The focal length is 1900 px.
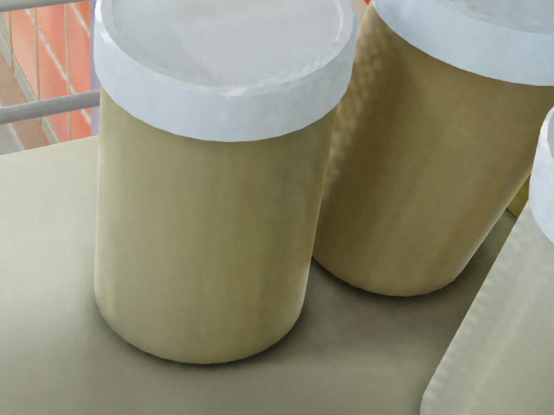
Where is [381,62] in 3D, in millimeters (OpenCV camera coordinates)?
(21, -30, 388)

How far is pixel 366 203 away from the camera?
0.41 meters

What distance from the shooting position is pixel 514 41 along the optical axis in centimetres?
36.7

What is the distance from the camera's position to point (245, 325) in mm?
396

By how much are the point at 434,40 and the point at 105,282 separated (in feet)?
0.29

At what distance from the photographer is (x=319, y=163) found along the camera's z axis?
0.38 m

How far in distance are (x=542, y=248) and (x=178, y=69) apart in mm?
75

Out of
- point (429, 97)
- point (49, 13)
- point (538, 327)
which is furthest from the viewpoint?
point (49, 13)

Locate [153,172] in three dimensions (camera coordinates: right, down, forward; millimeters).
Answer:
(-24, -7, 368)

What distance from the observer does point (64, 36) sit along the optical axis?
1.24 metres

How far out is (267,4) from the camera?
0.37 metres

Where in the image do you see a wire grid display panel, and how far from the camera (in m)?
(66, 75), 1.139 m

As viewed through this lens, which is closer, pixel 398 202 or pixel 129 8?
pixel 129 8

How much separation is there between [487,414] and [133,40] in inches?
3.93

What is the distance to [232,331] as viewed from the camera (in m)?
0.40

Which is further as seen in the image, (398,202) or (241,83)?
(398,202)

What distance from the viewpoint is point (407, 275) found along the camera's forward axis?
0.42 metres

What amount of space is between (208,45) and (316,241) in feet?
0.26
